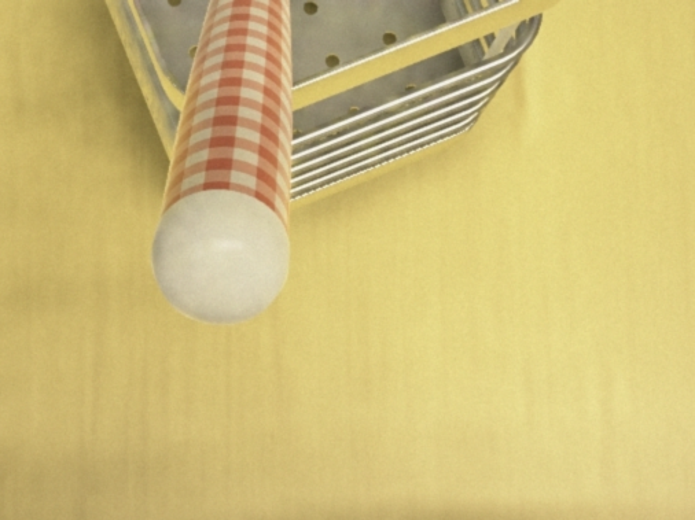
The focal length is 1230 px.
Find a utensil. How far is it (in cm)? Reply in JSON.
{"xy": [239, 62], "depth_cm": 15.5}
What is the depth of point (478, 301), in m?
0.284
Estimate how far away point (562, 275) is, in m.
0.285
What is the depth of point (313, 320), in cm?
28.4
